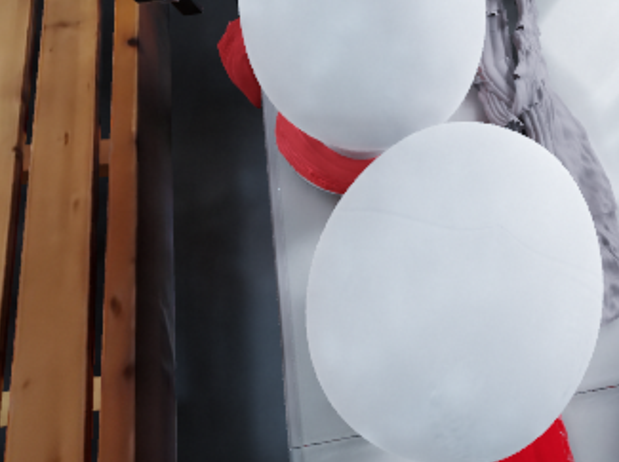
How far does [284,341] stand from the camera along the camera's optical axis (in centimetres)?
45.8

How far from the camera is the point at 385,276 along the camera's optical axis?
196 mm

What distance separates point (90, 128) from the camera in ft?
2.56

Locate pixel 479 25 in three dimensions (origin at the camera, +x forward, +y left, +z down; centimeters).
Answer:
(26.6, -10.6, -12.5)

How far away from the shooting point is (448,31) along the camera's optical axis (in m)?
0.25

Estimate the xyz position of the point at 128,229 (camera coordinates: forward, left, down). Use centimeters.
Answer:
(72.8, 22.4, -0.4)

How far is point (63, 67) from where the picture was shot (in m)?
0.81

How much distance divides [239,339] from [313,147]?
2.648ft

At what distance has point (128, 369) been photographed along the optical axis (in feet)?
2.20

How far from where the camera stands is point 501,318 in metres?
0.18

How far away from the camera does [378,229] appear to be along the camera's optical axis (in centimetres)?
20.6

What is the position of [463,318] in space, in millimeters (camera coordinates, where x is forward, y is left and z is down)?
(180, -65, 35)

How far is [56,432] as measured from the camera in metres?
0.66
